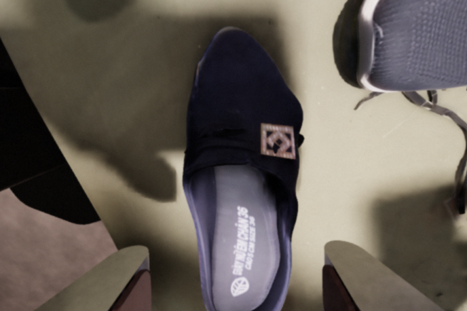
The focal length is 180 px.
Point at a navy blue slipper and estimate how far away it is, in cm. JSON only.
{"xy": [261, 206], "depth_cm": 14.5}
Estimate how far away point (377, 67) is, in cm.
11.2
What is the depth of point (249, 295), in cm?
13.9
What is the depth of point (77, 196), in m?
0.48
